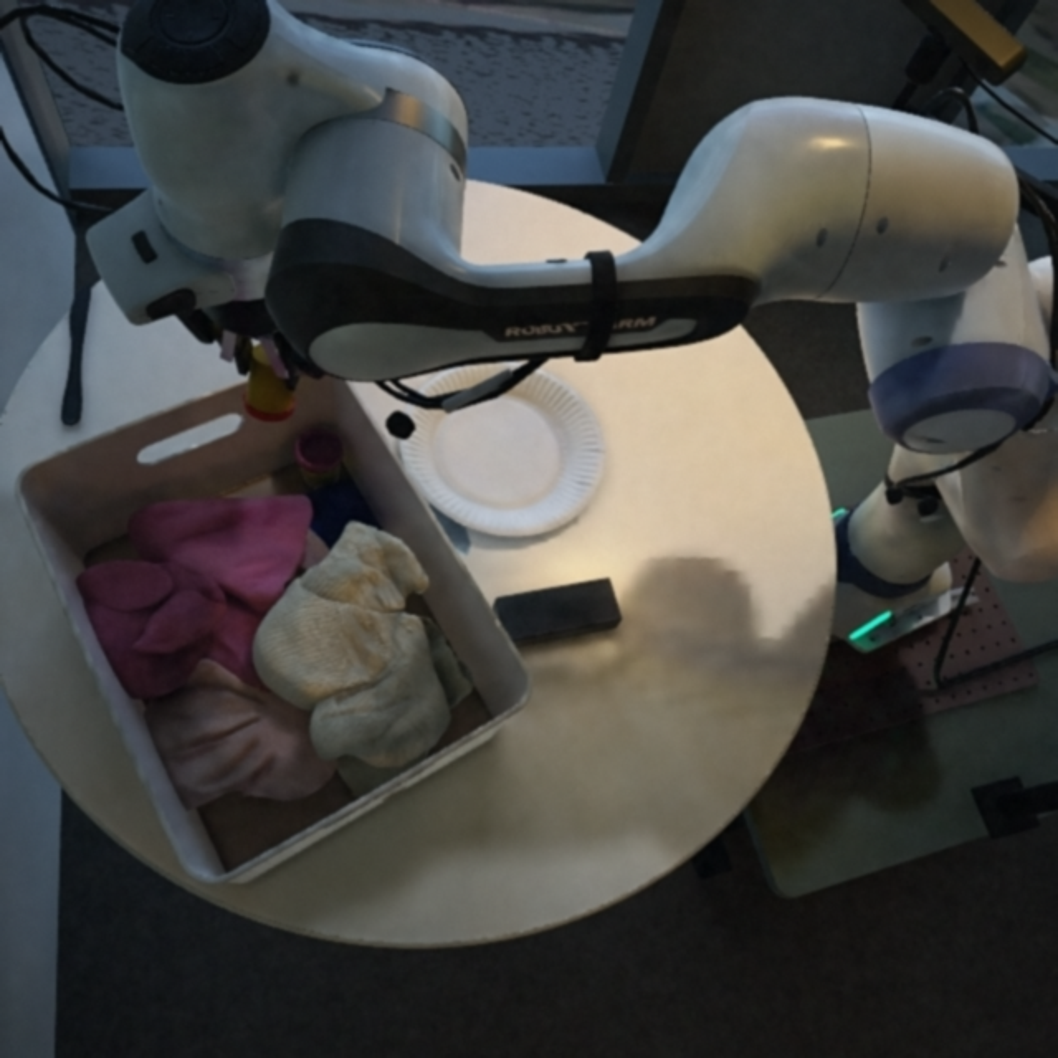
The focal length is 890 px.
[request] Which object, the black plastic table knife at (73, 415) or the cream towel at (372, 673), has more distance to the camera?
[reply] The black plastic table knife, by depth.
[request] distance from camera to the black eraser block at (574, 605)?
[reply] Around 907 millimeters.
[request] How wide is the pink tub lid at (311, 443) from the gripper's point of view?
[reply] Just about 48 millimeters.
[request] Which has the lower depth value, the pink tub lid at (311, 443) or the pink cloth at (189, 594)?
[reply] Pretty sure it's the pink cloth.
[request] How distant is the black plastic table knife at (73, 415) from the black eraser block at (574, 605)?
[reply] Looks like 560 millimeters.
